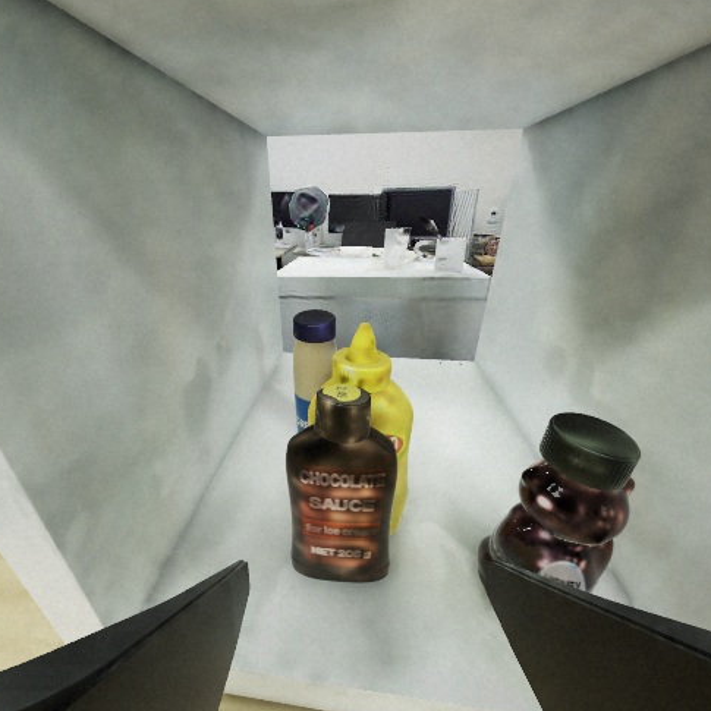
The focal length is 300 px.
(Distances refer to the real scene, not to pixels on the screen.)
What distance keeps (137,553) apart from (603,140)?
469mm

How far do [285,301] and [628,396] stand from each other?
0.61 m

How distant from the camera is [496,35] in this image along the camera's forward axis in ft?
0.48

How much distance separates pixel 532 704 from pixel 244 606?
0.20 metres

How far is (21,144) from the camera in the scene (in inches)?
3.87

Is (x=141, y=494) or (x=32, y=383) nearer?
(x=32, y=383)

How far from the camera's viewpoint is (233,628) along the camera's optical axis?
3.27 inches

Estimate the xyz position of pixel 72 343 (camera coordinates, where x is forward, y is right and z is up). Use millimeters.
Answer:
(133, -142, 8)

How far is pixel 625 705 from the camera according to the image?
62 millimetres

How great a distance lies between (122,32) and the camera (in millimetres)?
122

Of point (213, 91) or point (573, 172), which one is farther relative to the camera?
point (573, 172)

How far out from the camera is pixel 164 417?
0.21 meters

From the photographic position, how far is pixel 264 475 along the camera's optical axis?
307mm

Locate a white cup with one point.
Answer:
(398, 238)

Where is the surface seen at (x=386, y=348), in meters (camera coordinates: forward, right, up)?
(0.733, 0.061, 0.032)

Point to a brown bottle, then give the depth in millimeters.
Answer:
(355, 477), 180 millimeters

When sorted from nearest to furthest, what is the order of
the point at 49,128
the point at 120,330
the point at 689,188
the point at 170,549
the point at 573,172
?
1. the point at 49,128
2. the point at 120,330
3. the point at 689,188
4. the point at 170,549
5. the point at 573,172

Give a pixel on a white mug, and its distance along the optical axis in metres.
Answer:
[447, 251], 0.691 metres

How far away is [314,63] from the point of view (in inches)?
6.54

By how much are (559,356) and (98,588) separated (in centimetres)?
39.2
